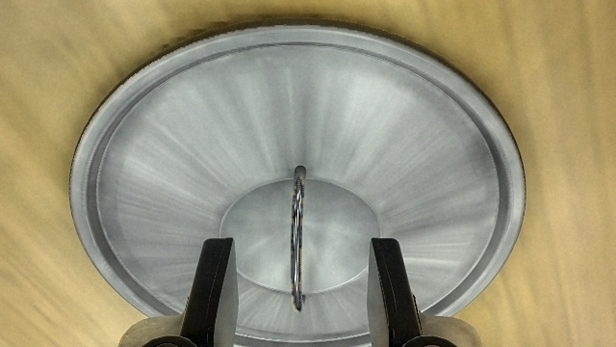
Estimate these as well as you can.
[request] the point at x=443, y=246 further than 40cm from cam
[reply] No
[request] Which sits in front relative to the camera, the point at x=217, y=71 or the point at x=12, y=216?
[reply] The point at x=217, y=71
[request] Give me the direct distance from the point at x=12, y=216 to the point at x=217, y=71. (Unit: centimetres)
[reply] 7.9cm
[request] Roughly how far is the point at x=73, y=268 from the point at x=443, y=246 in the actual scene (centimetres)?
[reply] 11.0cm
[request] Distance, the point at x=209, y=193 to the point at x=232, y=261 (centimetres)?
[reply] 2.1cm
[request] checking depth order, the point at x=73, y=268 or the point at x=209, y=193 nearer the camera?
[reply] The point at x=209, y=193
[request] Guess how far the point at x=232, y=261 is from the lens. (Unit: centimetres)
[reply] 14.3cm
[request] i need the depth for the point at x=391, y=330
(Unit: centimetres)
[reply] 11.6cm
